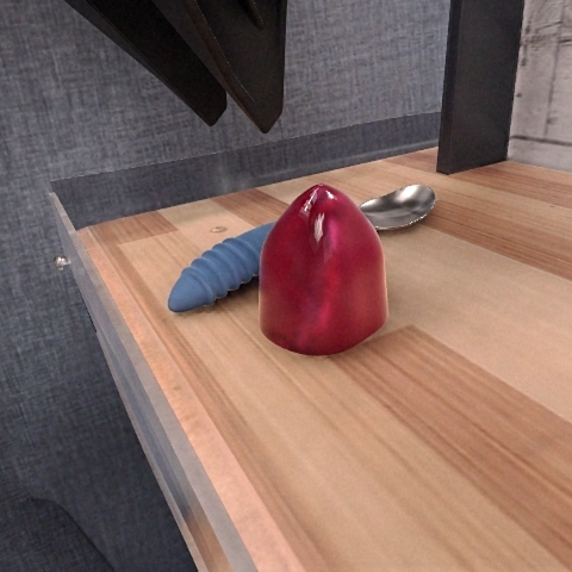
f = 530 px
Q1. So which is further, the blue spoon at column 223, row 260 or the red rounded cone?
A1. the blue spoon

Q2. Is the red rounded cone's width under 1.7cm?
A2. nope

